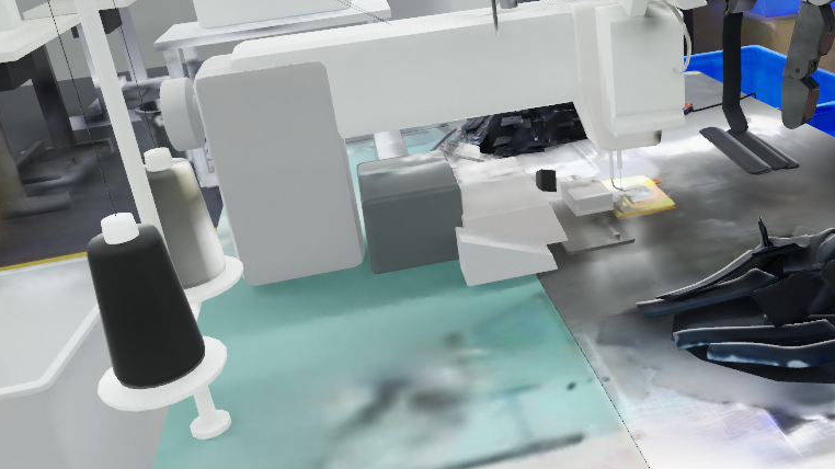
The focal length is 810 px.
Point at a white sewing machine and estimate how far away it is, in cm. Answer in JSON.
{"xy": [617, 84], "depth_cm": 94.5}
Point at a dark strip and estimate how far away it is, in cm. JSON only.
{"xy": [731, 57], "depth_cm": 130.1}
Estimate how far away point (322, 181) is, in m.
0.95
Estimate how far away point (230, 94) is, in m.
0.90
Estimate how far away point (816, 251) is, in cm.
85.6
